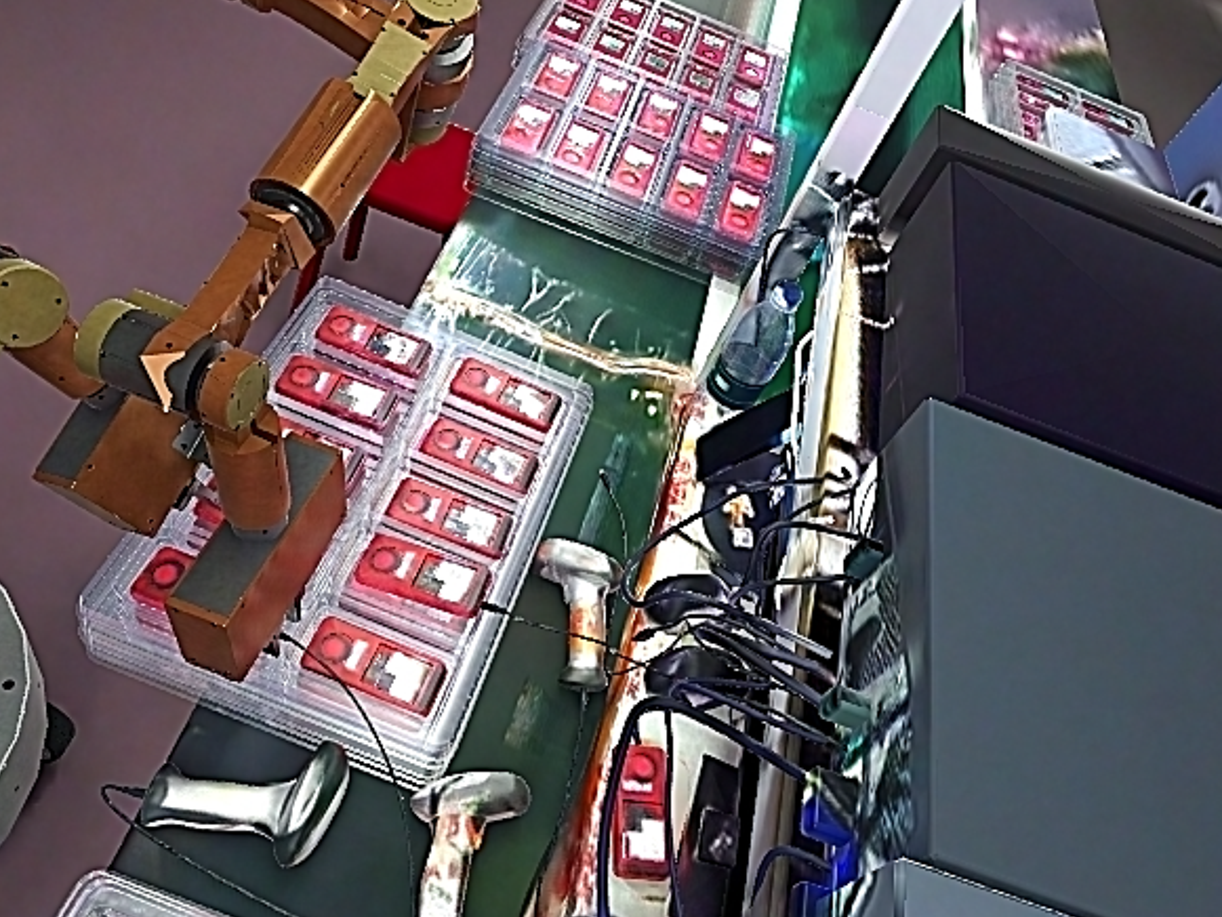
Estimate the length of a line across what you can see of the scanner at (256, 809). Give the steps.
Actual span ≈ 14.7 cm
Edges: (145, 825), (342, 798)
Span in the image = √((342 − 145)² + (825 − 798)²) = 199 px
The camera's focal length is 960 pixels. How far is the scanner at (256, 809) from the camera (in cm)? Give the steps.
Distance = focal length × actual span ÷ span in the image = 960 × 14.7 ÷ 199 = 70.9 cm
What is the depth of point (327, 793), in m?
0.75
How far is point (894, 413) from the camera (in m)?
0.71
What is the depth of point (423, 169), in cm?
177.0
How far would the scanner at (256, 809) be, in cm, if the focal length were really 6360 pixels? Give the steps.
Distance = focal length × actual span ÷ span in the image = 6360 × 14.7 ÷ 199 = 469.8 cm
